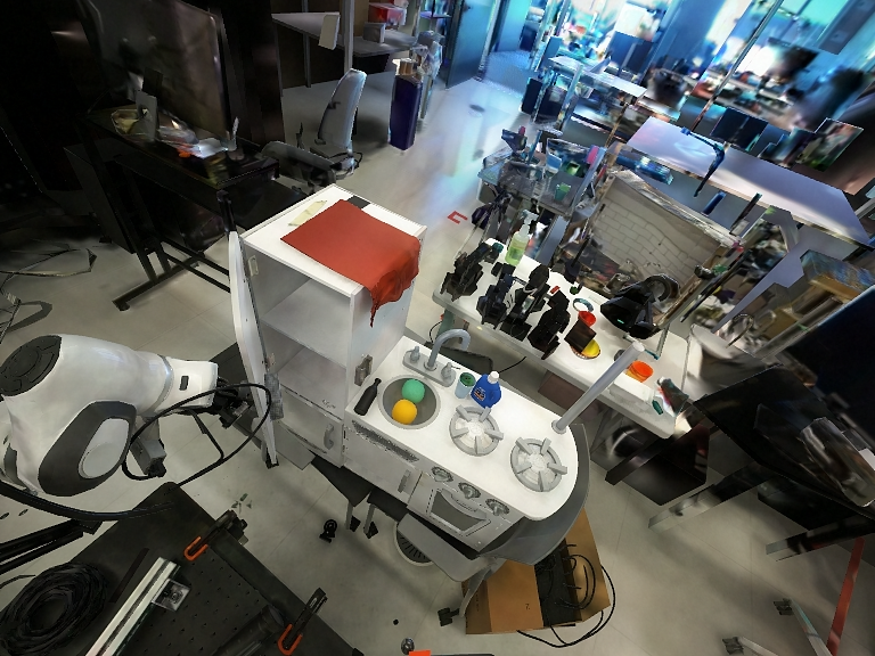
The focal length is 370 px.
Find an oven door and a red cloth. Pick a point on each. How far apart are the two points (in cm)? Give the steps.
Oven door: pixel (457, 518), depth ~ 106.2 cm
Red cloth: pixel (384, 270), depth ~ 70.9 cm
Difference in the image plane ~ 67.2 cm
Depth difference = 106.2 - 70.9 = 35.3 cm
Total distance = sqrt(difference in the image plane**2 + depth difference**2) = sqrt(67.2**2 + 35.3**2) = 75.9 cm
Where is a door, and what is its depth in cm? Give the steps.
Location: (393, 474)
Edge pixels: (343, 441), (415, 484)
Size in the image = sqrt((415 - 343)**2 + (484 - 441)**2) = 84 px
Physical size ~ 23.6 cm
Distance = focal length * physical size / size in the image = 370 * 23.6 / 84 = 104.0 cm
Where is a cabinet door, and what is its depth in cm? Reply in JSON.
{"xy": [246, 350], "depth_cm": 57.2}
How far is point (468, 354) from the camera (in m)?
2.11
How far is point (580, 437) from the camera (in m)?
1.14
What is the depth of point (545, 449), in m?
0.94
